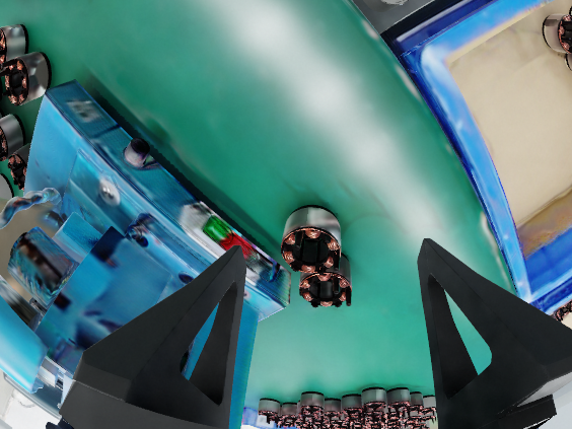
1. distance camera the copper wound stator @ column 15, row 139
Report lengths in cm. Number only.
22.5
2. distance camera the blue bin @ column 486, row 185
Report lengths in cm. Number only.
19.8
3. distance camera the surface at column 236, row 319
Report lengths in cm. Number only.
10.7
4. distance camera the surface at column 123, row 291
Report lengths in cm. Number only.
16.8
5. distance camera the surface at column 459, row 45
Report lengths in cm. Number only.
14.4
